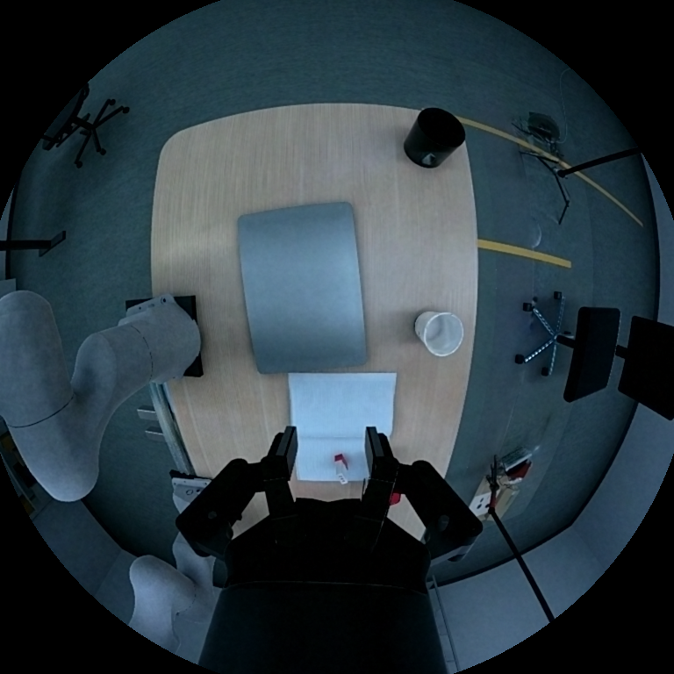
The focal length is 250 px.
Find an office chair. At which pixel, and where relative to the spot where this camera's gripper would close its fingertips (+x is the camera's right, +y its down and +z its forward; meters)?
[597, 350], offset (1.272, -0.008, 0.545)

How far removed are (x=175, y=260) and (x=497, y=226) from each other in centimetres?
143.4

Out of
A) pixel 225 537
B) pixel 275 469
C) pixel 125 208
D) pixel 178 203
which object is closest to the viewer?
pixel 225 537

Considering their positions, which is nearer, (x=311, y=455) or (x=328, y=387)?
(x=328, y=387)

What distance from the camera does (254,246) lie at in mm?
405

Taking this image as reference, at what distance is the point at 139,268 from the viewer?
42.06 inches

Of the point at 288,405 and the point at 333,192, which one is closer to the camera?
the point at 333,192

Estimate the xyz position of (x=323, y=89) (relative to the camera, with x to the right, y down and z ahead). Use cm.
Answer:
(-7.5, -136.0, 85.4)

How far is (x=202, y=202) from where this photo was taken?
1.286 ft

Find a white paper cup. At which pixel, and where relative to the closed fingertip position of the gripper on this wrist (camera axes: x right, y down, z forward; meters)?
(443, 325), offset (0.208, -0.097, 0.273)

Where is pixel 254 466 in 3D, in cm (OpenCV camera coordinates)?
(-4.8, 7.5, 12.4)

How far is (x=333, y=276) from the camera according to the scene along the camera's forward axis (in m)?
0.421

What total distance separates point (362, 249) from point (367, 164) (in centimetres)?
17.4

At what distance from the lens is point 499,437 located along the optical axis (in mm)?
1366

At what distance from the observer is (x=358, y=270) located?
0.419m

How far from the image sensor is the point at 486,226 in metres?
1.051

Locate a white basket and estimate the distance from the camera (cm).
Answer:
(513, 465), 129.3 cm

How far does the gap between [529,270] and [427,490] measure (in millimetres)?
1556

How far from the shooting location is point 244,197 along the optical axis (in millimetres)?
394

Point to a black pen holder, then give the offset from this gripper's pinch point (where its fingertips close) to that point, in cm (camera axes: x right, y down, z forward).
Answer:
[442, 139], offset (21.6, -46.9, 18.2)

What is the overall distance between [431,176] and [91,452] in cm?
69.6

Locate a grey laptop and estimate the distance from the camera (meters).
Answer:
(294, 276), 0.419 meters
